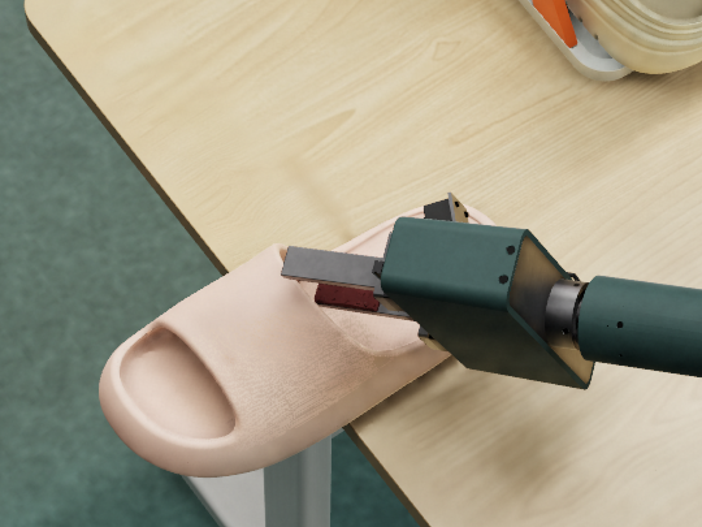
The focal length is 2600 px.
For this image, determine the depth of the point at x=476, y=227. Use a full sentence.
From the viewpoint of this photo, the point at x=476, y=227 is 136 cm away.

For this image, determine the depth of the point at x=1, y=519. Use a full sentence.
From the viewpoint of this photo, the point at x=1, y=519 is 218 cm away.

For this image, determine the depth of the point at x=298, y=145. Use a full sentence.
From the viewpoint of this photo, the point at x=298, y=145 is 162 cm away.

For this image, determine the depth of the point at x=297, y=306. Use a full sentence.
From the viewpoint of this photo, the point at x=297, y=306 is 147 cm away.

